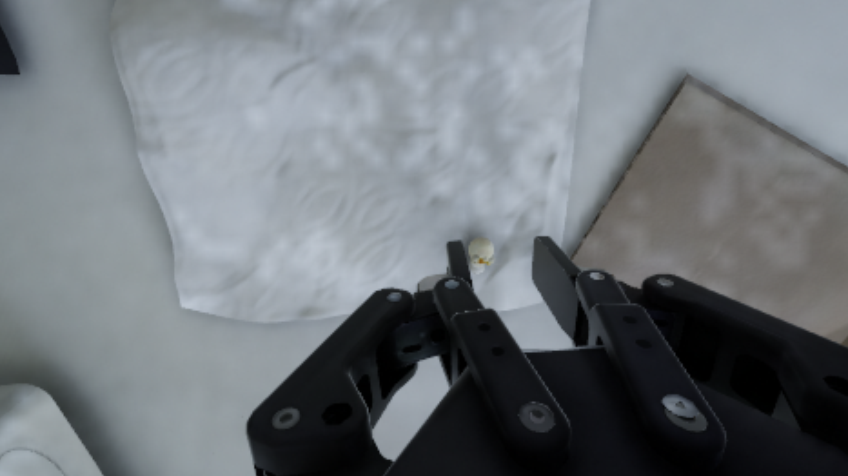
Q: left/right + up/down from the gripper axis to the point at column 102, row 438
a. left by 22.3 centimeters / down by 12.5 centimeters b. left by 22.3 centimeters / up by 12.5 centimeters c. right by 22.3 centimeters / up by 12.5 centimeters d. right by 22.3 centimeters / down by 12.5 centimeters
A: a
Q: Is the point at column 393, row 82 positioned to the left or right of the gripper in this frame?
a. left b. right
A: a
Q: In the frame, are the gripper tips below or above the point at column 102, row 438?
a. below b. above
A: b
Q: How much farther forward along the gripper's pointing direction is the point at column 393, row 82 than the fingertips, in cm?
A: 1.8 centimeters
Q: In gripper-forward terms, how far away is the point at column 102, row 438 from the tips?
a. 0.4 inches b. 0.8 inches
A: b
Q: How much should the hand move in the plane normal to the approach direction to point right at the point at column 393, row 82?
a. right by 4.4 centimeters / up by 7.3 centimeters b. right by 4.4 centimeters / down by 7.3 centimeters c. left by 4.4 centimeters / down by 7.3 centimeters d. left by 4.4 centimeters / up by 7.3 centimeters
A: d
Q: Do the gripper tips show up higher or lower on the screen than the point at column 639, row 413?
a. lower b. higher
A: b
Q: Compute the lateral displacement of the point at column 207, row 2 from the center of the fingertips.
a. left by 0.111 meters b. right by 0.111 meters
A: a
